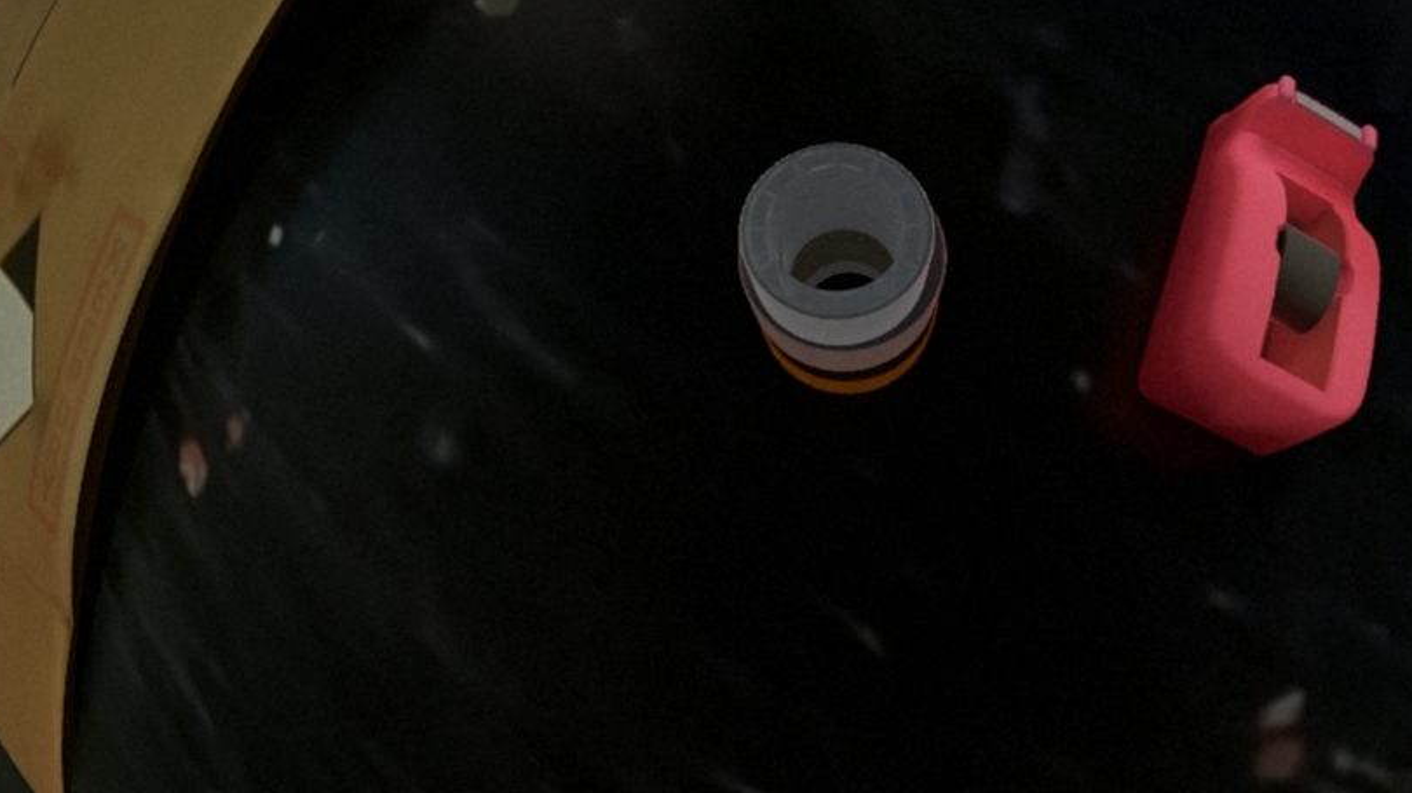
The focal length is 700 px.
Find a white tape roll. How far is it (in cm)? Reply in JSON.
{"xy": [872, 307], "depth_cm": 12.4}
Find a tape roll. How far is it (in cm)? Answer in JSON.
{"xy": [863, 380], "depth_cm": 15.6}
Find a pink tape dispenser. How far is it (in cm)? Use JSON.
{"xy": [1229, 295], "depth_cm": 13.5}
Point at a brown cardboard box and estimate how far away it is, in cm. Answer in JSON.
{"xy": [128, 124], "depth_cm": 21.8}
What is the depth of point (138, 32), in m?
0.230
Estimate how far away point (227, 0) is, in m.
0.225
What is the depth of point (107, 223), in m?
0.208
